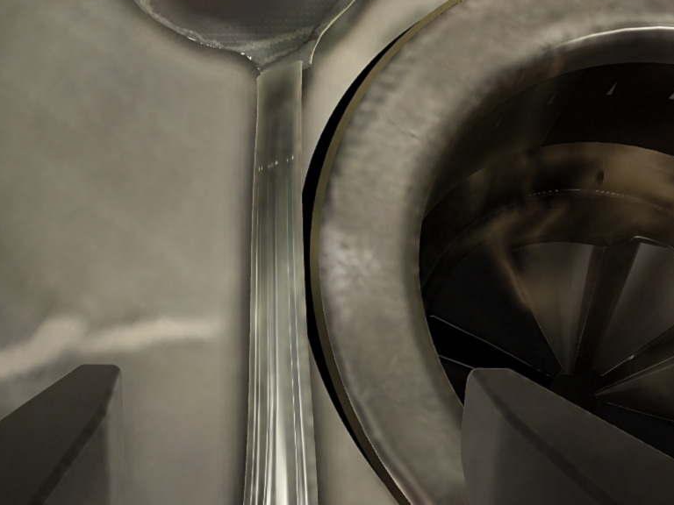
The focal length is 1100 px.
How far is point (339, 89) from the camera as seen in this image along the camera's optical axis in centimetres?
17.5

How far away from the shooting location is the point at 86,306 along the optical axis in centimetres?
15.5

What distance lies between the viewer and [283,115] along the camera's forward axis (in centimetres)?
15.7

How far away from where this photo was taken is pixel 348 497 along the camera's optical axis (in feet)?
0.489

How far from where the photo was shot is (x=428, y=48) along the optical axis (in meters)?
0.177

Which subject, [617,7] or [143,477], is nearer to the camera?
[143,477]

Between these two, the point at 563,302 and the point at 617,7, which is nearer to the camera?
the point at 617,7

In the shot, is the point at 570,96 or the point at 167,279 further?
the point at 570,96

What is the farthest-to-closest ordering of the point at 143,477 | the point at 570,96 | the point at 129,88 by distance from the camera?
the point at 570,96
the point at 129,88
the point at 143,477

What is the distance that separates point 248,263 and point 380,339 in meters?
0.022

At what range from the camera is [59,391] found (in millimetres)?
98

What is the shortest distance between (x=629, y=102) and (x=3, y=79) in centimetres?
11.1

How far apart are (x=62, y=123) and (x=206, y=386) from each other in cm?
4.7

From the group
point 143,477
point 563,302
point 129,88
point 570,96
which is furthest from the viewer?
point 563,302

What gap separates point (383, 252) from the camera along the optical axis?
16.3cm

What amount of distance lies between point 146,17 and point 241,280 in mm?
47

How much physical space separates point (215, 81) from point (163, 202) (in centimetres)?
2.3

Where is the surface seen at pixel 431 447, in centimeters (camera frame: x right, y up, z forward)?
(1.3, -2.7, 15.2)

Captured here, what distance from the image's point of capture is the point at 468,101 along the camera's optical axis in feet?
0.577

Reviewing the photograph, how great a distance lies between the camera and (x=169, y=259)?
160 millimetres

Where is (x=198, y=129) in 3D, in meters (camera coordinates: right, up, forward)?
(-0.021, 0.019, 0.169)

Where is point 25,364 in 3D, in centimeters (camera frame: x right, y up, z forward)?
(-4.4, -1.6, 15.1)

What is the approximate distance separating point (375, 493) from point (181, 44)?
0.077 metres
